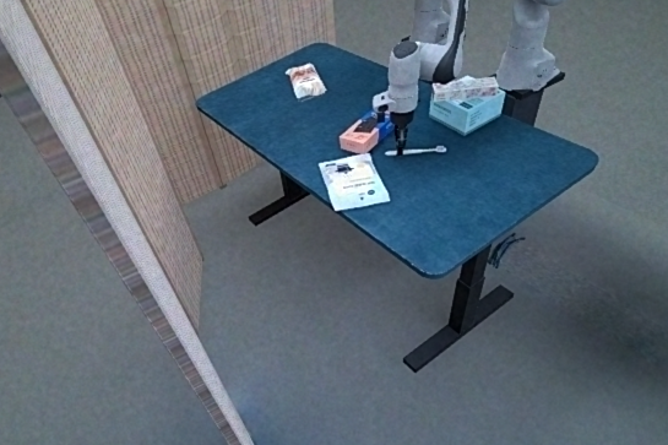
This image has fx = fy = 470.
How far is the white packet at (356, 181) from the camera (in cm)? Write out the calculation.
Physical span ≈ 16.8 cm
Edge pixels: (327, 188), (378, 176)
Span in the image = √((378 − 327)² + (188 − 176)²) = 52 px
Distance = focal length × physical span / span in the image = 470 × 16.8 / 52 = 151.8 cm
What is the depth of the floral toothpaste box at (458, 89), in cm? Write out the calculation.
Physical span ≈ 20.8 cm
Edge pixels: (431, 92), (498, 86)
Span in the image = √((498 − 431)² + (92 − 86)²) = 67 px
Distance = focal length × physical span / span in the image = 470 × 20.8 / 67 = 145.9 cm
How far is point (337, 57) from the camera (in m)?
2.093
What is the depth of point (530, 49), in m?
1.565
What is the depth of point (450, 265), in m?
1.225
